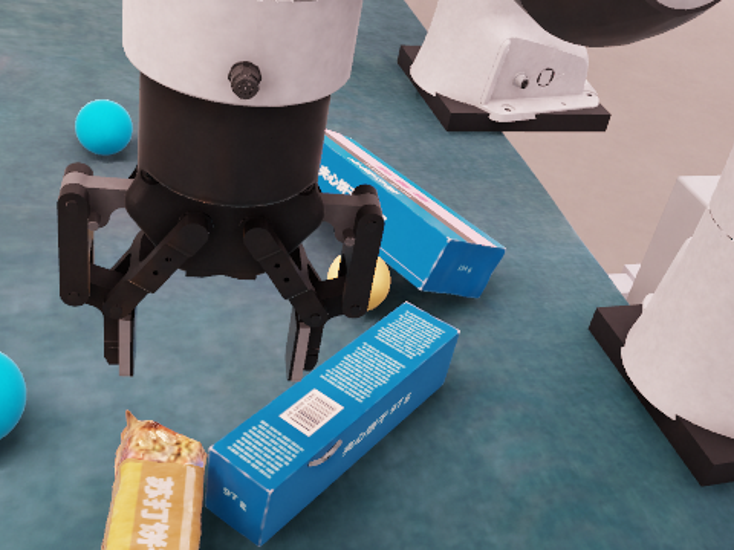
Question: How far from the camera would you say the blue oreo box at <396, 352> is? Round it.
Answer: Approx. 0.64 metres.

Question: Which is closer to where the photo was taken from, the yellow cookie pack at <162, 500> or the small blue ball at <100, 135>?
Answer: The yellow cookie pack.

Question: I want the one farther from the camera, the spot at <546, 87> or the spot at <251, 527>.
Answer: The spot at <546, 87>.

Question: What distance separates the yellow cookie pack at <162, 500> from the small blue ball at <100, 135>? Round it.
Answer: Approx. 0.43 metres.

Question: In terms of distance from the camera, by what margin does the spot at <431, 42> exceed the spot at <164, 109>? Round it.
Answer: Approx. 0.69 metres.

Question: Tell me the distance between the camera and the spot at <387, 205>. Round it.
Answer: Approx. 0.74 metres.

